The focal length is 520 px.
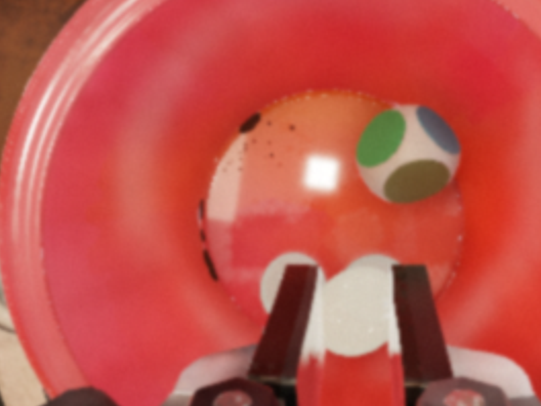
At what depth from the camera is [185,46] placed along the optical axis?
0.371ft

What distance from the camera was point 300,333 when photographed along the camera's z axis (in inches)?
3.08

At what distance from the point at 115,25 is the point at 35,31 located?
73 mm

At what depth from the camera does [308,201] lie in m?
0.144

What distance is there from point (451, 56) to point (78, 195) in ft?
0.299

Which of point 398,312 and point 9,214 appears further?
point 9,214

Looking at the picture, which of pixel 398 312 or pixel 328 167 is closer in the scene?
pixel 398 312

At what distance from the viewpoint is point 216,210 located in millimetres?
148

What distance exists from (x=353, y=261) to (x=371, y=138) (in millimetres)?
38

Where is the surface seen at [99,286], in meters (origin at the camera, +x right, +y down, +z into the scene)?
(-0.042, 0.020, 0.122)

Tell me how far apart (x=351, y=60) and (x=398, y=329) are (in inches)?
2.99

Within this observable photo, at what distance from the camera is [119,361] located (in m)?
0.120

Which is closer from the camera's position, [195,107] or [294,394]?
[294,394]

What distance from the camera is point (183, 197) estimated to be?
14.4 cm

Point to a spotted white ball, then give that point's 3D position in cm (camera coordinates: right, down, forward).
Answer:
(417,165), at (3.3, -0.9, 11.4)

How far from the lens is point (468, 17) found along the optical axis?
0.097 metres

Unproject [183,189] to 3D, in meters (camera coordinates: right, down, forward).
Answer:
(-0.024, -0.004, 0.144)

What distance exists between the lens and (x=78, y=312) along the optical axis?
0.380 ft
